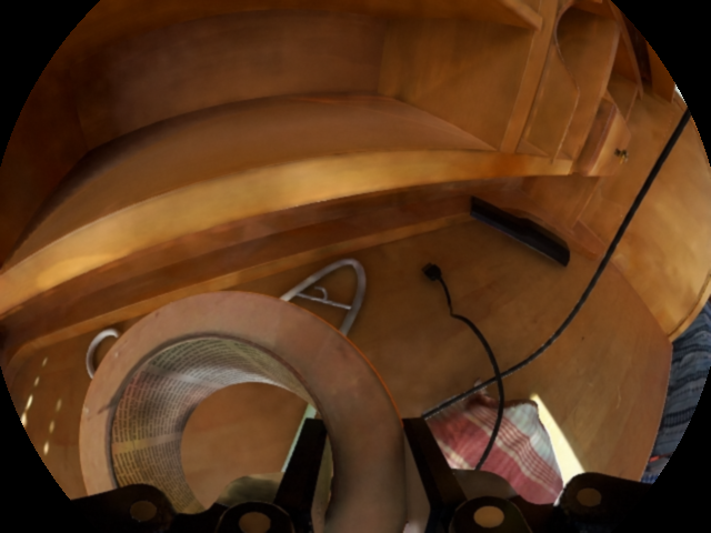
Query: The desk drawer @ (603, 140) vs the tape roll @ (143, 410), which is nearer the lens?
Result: The tape roll is the nearer one.
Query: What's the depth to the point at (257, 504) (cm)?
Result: Roughly 2.6 cm.
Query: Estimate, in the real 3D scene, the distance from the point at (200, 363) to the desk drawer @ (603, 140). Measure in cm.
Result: ~33.7 cm
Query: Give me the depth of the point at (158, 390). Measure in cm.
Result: The depth is 7.1 cm.
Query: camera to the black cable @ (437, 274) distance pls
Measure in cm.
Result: It's about 24.3 cm away.
